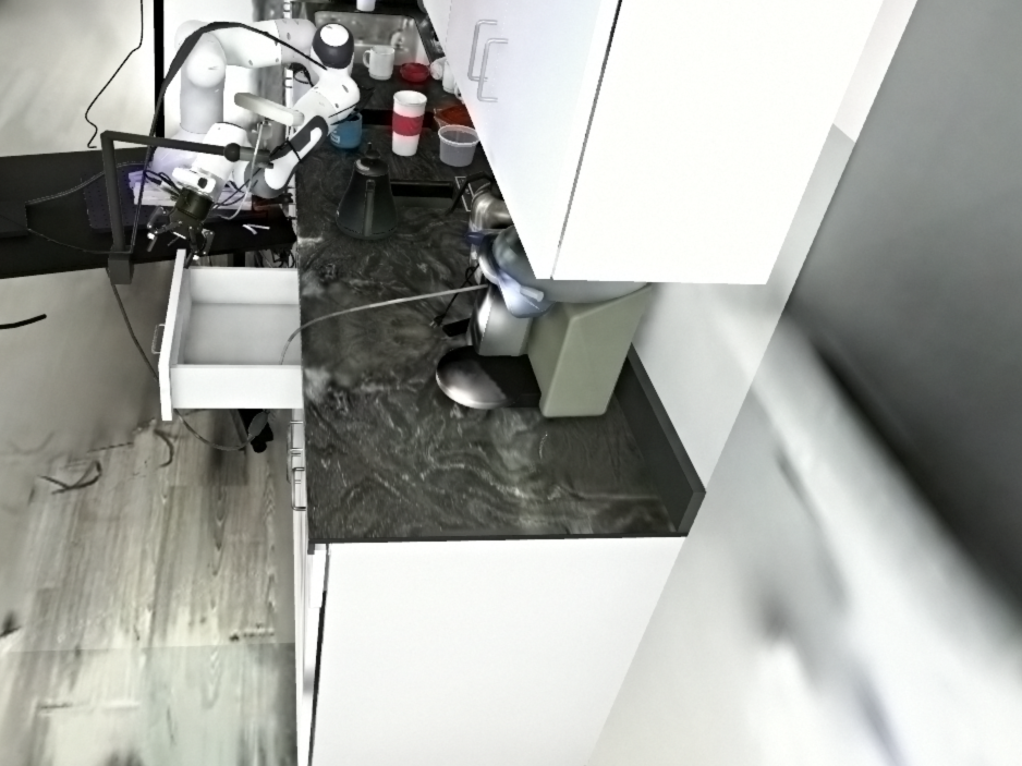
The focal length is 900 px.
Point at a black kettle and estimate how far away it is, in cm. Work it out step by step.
Position in the image: (378, 208)
Endpoints: (365, 239), (369, 175)
Span in the image = √((369 - 365)² + (239 - 175)²) = 64 px
Actual span ≈ 15.3 cm
Depth = focal length × actual span / span in the image = 900 × 15.3 / 64 = 215.2 cm
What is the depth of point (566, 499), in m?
1.512
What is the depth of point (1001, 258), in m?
0.860
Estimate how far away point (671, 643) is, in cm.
153.5
